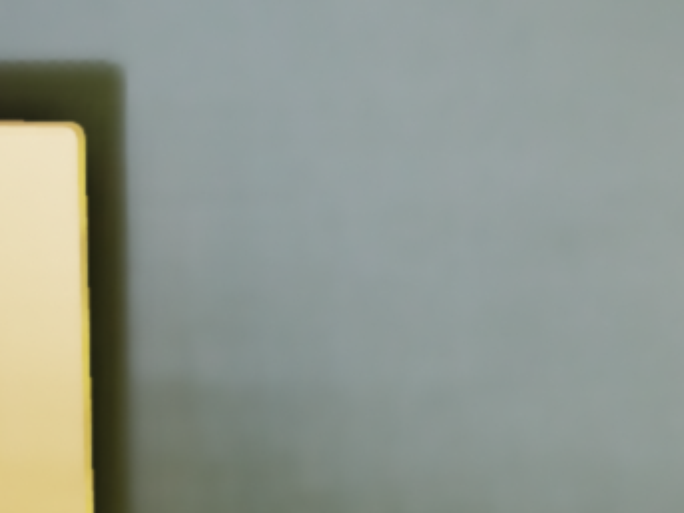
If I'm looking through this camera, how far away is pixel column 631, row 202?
15.5 cm.
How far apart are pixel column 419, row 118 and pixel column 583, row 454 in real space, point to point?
3.3 cm.
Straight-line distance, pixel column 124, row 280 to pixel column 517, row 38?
4.1 cm.
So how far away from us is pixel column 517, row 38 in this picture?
15.4 cm.
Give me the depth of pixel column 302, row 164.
15.7 cm.
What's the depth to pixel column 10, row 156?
14.8 cm.
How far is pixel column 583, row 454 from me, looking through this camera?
15.9 cm.
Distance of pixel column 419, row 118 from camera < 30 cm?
Yes.
